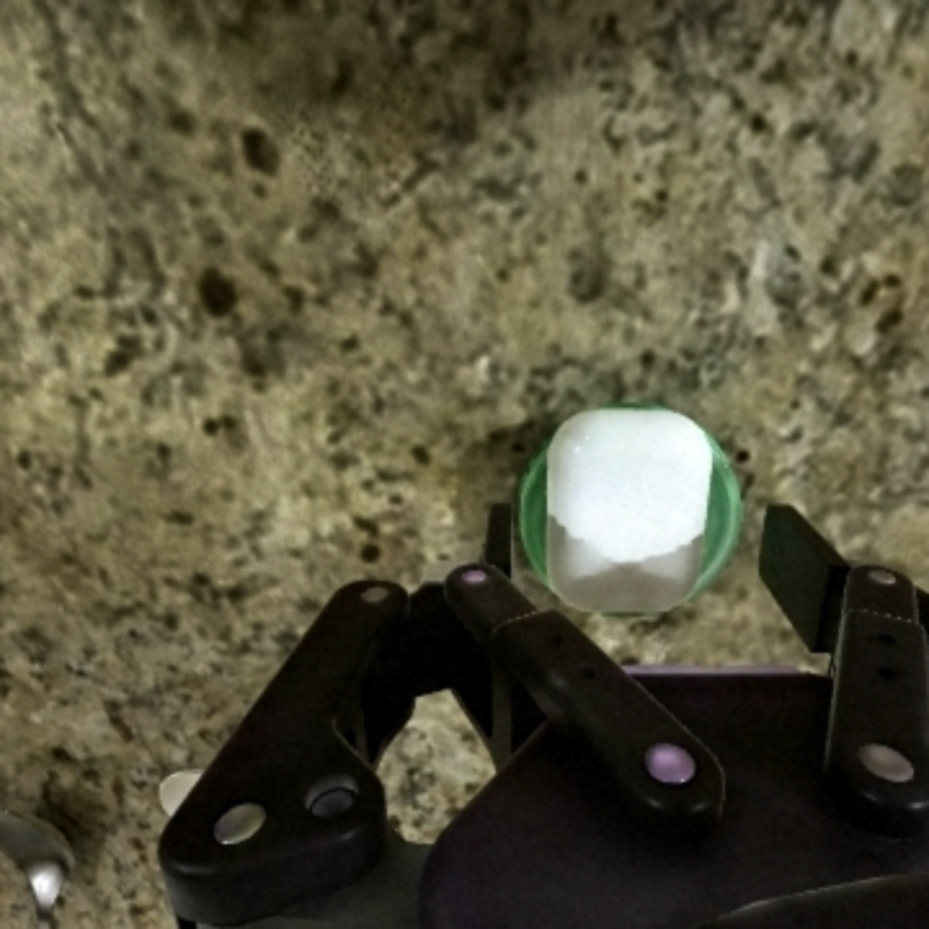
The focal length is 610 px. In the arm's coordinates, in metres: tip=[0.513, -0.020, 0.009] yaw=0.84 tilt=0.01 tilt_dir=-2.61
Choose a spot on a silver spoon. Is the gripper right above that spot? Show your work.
Silver spoon: at (19, 847)
Where the gripper would land: (628, 511)
Gap right in the picture ≈ -0.233 m
Gap up in the picture ≈ -0.158 m
Picture right, in the arm's axes = (cos(yaw), sin(yaw)) = (cos(0.84), sin(0.84)) = (0.667, 0.745)
Picture up, in the arm's axes = (-sin(yaw), cos(yaw)) = (-0.745, 0.667)
Move = gap right * picture right + gap up * picture up = -0.233 * (0.667, 0.745) + (-0.158) * (-0.745, 0.667) = (-0.038, -0.279) m
Target = tip + move = (0.513, -0.020) + (-0.038, -0.279) = (0.475, -0.299) m
Length of the move = sqrt((-0.038)^2 + (-0.279)^2) = 0.282 m
Lined up (within 0.02 m)? 0.282 >= 0.02, so no
